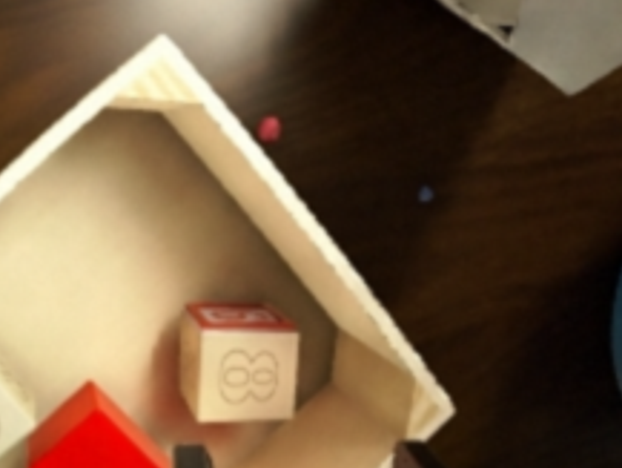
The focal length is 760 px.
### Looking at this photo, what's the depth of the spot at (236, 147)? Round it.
0.18 m

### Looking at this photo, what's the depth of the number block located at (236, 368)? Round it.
0.22 m

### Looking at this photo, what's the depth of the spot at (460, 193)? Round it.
0.28 m

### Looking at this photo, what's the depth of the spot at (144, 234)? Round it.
0.24 m

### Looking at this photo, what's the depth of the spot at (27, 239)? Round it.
0.22 m

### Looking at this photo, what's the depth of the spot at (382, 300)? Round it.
0.27 m

